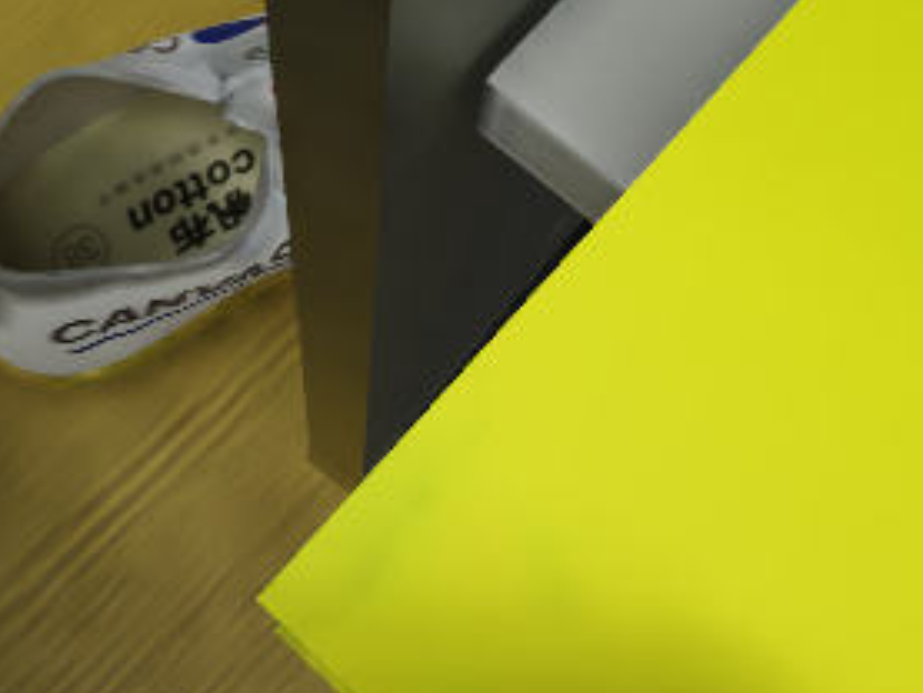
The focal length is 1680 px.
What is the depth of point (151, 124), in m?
0.526
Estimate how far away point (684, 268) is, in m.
0.137
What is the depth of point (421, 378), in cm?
33.4
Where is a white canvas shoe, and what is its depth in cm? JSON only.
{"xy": [104, 204], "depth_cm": 51.7}
